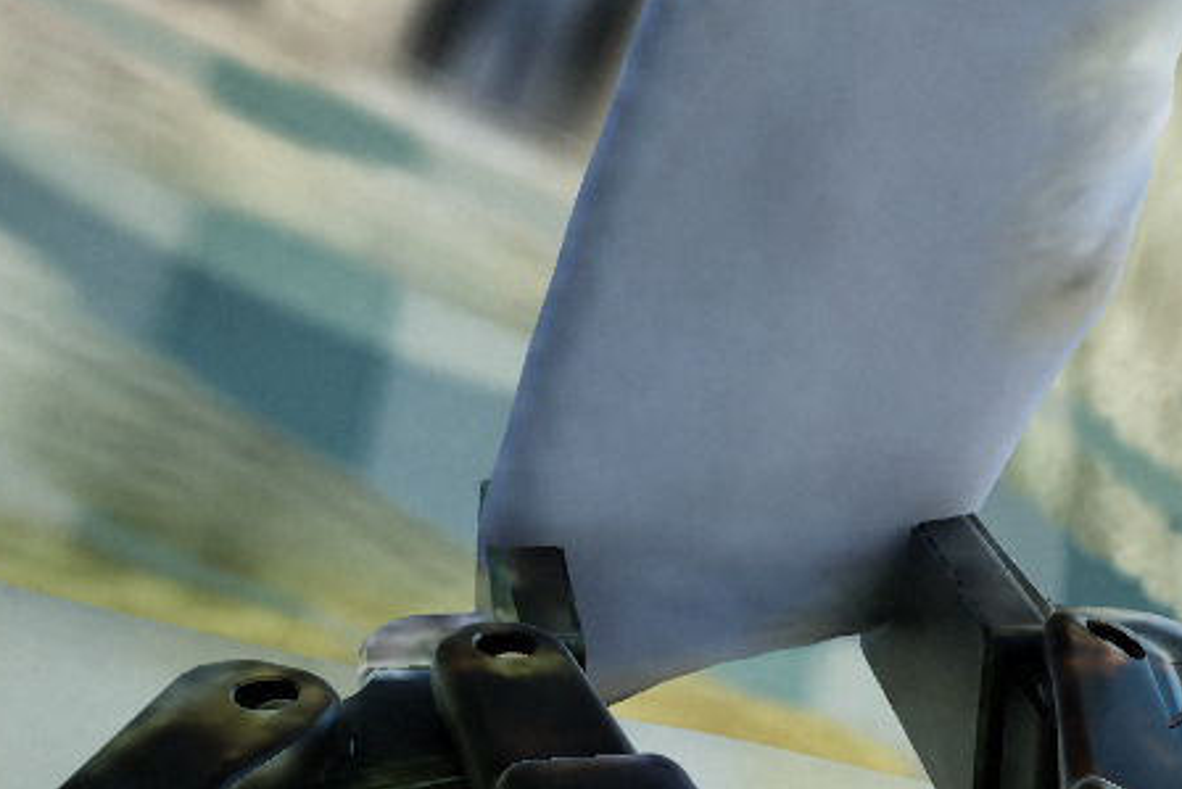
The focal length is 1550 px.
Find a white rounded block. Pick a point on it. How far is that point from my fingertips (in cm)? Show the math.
Where the fingertips would meet: pixel (710, 557), depth ~ 16.7 cm
White rounded block: pixel (903, 130), depth ~ 13.4 cm
Ahead = object depth - fingertip depth = 13.4 - 16.7 = -3.3 cm
Right of the fingertips ~ 1.0 cm
Down from the fingertips ~ -4.2 cm
Distance = sqrt(ahead**2 + right**2 + down**2) = sqrt((-3.3)**2 + 1.0**2 + (-4.2)**2) = 5.4 cm
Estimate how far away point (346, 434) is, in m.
0.254
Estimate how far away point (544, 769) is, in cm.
9.6
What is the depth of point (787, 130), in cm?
13.4
